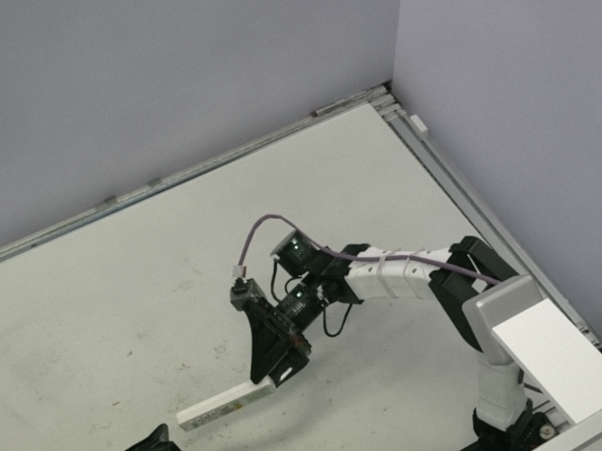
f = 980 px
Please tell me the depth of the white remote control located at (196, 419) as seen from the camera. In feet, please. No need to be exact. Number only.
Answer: 5
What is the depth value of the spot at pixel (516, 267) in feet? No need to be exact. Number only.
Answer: 6
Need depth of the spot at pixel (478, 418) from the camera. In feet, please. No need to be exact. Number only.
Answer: 5
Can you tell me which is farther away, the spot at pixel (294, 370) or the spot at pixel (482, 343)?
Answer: spot at pixel (294, 370)
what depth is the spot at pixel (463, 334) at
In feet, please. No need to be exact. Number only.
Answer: 4
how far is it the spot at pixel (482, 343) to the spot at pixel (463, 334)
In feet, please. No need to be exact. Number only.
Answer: 2
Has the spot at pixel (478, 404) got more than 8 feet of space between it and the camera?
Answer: no
